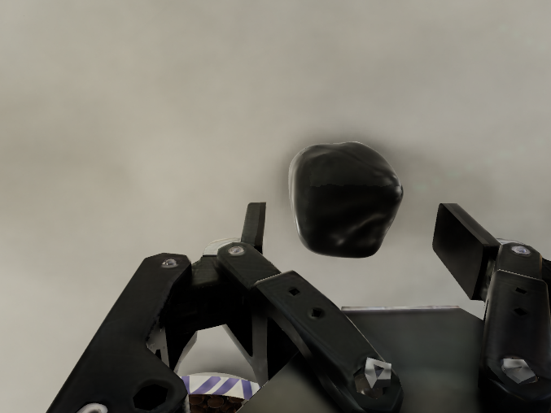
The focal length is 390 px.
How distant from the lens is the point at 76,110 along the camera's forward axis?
0.679ft

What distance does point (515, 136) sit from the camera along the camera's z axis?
0.213m

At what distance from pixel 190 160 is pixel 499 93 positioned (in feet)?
0.559

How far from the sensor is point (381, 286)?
251 millimetres

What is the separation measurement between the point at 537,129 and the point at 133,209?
0.232 metres

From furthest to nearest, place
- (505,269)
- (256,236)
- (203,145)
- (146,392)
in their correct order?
1. (203,145)
2. (256,236)
3. (505,269)
4. (146,392)

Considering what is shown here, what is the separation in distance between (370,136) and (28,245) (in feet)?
0.682

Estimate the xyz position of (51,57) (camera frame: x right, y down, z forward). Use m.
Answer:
(-0.110, -0.074, 0.197)

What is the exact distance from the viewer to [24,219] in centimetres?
23.1

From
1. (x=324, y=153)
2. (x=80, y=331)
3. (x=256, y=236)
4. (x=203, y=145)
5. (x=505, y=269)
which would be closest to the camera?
(x=505, y=269)

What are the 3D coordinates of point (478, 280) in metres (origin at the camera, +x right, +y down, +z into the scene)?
(0.068, 0.025, 0.129)

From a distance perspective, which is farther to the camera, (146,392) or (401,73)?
(401,73)

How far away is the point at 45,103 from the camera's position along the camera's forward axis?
0.675 ft

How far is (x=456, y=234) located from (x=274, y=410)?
0.334 ft

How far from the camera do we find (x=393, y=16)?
0.189 meters

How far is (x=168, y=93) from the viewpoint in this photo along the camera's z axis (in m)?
0.203

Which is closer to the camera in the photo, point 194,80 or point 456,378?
point 456,378

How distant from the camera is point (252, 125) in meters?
0.210

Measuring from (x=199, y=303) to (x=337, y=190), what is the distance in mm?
85

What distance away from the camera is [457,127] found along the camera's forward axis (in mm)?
210

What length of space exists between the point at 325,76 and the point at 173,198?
10.8 cm

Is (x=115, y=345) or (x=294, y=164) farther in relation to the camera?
(x=294, y=164)

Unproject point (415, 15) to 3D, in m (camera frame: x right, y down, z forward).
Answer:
(0.069, -0.094, 0.189)
